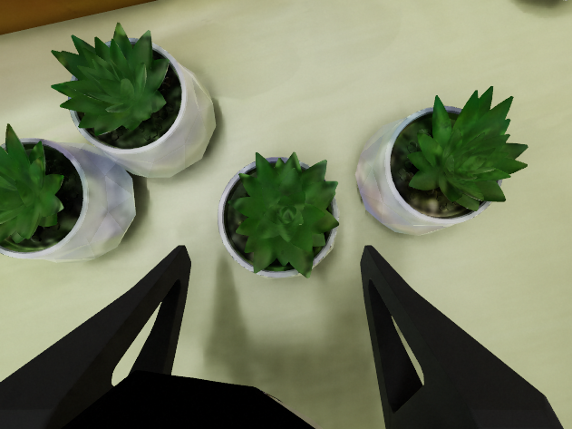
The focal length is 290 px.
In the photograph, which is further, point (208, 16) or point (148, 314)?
point (208, 16)

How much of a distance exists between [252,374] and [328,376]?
0.148 feet

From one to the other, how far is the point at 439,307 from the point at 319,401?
0.090 metres

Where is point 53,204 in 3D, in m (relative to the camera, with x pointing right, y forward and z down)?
(-0.098, 0.120, -0.004)

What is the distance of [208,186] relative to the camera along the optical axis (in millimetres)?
174

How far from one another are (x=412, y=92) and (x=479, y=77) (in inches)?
1.72

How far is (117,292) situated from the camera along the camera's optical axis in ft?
0.560

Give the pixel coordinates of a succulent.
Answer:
[272, 199]

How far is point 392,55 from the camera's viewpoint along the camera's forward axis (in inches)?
7.00

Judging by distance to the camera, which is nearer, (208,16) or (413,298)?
(413,298)

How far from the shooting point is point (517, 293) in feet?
0.563

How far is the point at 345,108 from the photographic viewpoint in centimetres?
17.6

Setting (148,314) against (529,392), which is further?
(148,314)

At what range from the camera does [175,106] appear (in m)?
0.137

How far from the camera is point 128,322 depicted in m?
0.086

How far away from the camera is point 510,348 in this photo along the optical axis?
0.170 meters

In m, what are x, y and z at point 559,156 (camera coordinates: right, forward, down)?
(0.168, 0.175, -0.036)

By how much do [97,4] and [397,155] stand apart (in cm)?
19.7
